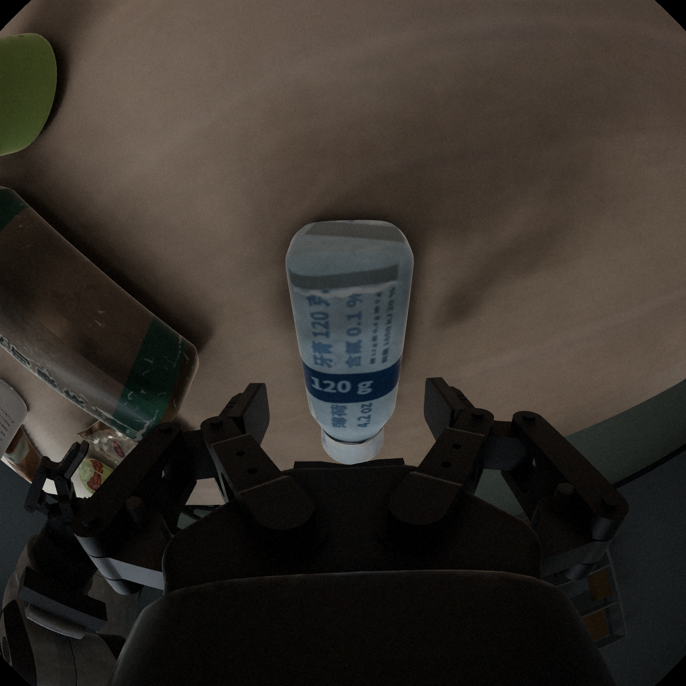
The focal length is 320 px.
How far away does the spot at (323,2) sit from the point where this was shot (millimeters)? 71 mm.
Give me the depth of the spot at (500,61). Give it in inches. 3.3 in.
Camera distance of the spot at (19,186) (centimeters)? 10.3 cm.
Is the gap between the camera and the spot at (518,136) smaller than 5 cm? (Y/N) N.
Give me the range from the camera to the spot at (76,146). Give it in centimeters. 9.8 cm.
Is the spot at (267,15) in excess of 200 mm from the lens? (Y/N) N.
